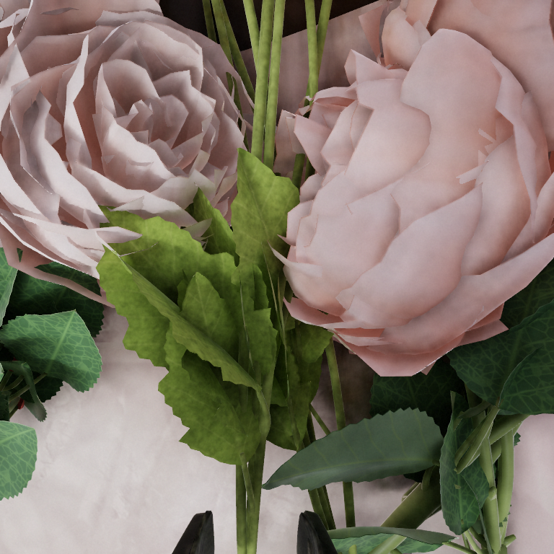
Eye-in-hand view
Find the distance between the surface at column 309, row 552 and the surface at column 280, row 454. (in centimetres) Tell me briefly.
=> About 4.1 cm apart.
Need depth of the surface at column 144, row 324 from the camera. (in centimetres) Tell me briefly.
=> Roughly 7.6 cm.
Work out how far the surface at column 40, row 19 is from the surface at column 146, row 18. (in centimetres) Tell me briefly.
=> Somewhere around 2.4 cm.
what is distance of the surface at column 131, row 71 to the camera
(in centimetres) Tell me briefly.
=> Looks like 7.6 cm.
Between the surface at column 131, row 71 and the surface at column 144, row 324, what's the distance, in centimetres? Tell me briefly.
=> Approximately 6.4 cm.
Find the distance between the surface at column 40, row 19 and the camera. (in centimetres) Tell me briefly.
=> 7.1 cm.
How far off is the surface at column 280, row 454 from whoever took this picture, in centimetres? Tell me briefly.
=> 11.4 cm, roughly.
